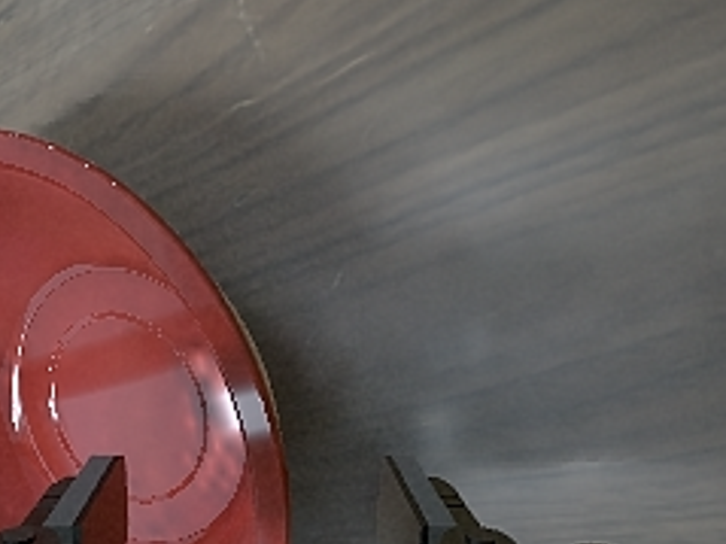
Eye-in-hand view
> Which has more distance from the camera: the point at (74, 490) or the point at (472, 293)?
the point at (472, 293)
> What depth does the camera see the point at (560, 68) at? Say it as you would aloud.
one hundred sixty-one millimetres
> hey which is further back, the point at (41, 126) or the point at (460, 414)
the point at (41, 126)
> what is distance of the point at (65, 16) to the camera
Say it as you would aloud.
two hundred one millimetres
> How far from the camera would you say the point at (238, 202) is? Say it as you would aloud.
one hundred eighty-nine millimetres
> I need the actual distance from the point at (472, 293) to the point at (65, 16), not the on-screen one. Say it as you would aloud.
one hundred forty-three millimetres
